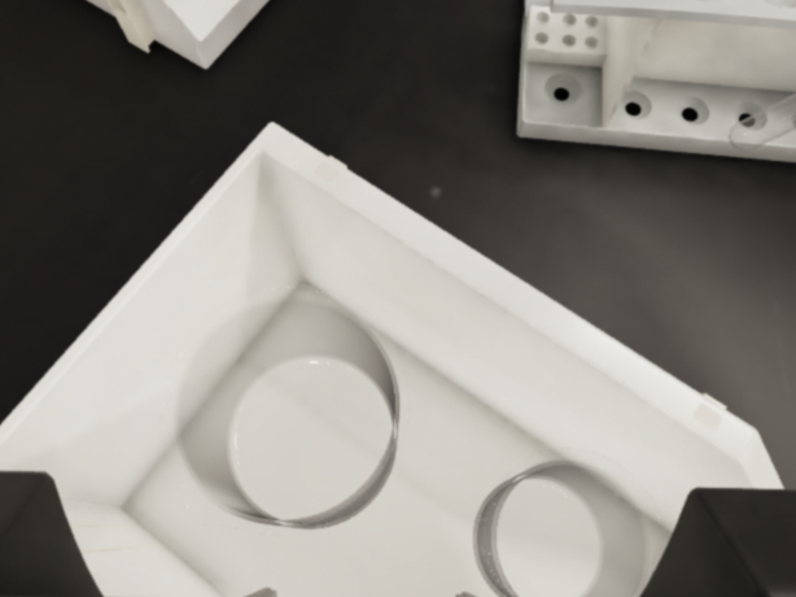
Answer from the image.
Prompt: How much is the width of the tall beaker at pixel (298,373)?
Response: Approximately 77 mm.

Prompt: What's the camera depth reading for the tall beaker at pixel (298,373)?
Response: Approximately 313 mm.

